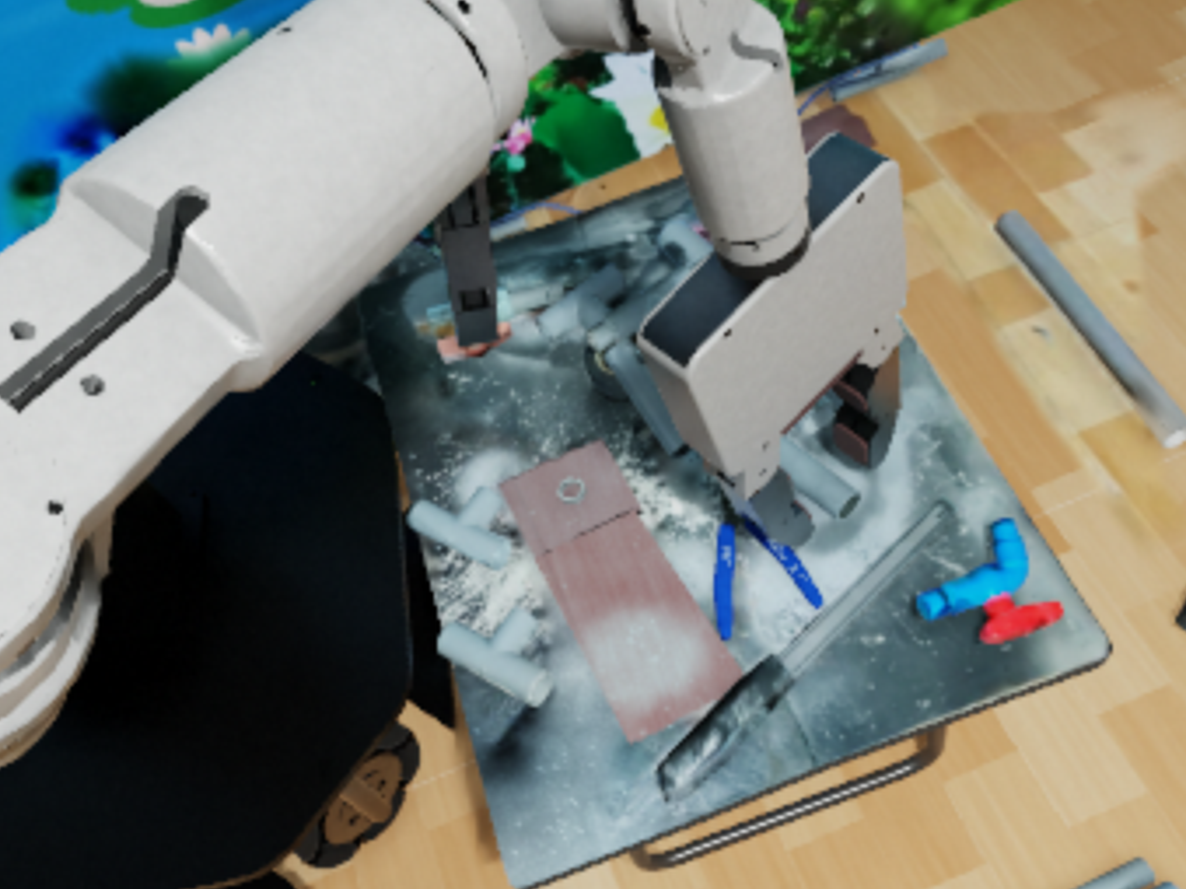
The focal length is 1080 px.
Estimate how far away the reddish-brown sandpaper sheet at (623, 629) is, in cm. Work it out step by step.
True size ≈ 8.7 cm
Edges: (584, 650), (692, 595)
Size in the image = √((692 − 584)² + (650 − 595)²) = 121 px
Depth = focal length × true size ÷ size in the image = 1080 × 8.7 ÷ 121 = 77.7 cm
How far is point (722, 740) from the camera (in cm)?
71.0
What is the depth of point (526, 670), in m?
0.748
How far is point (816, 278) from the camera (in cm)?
55.0
